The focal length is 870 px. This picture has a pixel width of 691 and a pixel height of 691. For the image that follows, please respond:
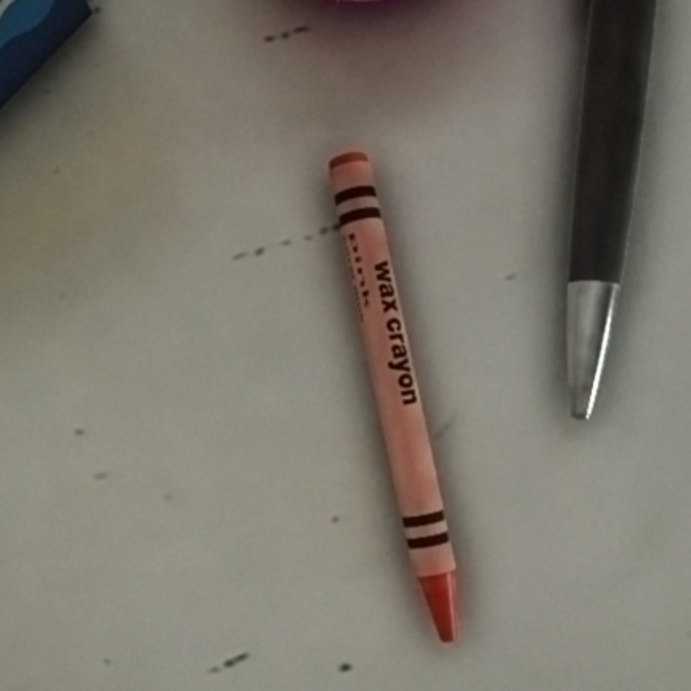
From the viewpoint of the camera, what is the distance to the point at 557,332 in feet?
0.557

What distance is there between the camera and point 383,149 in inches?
6.82

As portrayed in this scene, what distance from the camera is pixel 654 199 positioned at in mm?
173

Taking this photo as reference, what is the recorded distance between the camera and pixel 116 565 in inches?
6.40

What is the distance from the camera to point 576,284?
16.3 centimetres

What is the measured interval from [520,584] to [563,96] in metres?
0.094

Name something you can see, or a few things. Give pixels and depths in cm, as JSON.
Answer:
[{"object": "crayon", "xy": [401, 374], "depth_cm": 16.0}]

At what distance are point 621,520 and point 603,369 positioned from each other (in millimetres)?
29

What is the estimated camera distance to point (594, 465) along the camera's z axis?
0.167m

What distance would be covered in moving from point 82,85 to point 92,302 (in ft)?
0.135

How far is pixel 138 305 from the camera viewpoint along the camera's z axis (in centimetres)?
16.8

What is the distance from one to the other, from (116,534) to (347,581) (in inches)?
1.78

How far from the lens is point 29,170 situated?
0.561ft

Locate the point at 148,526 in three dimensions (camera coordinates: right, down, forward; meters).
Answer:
(-0.038, 0.035, 0.163)

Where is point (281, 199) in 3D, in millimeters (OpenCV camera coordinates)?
(-12, -27, 172)
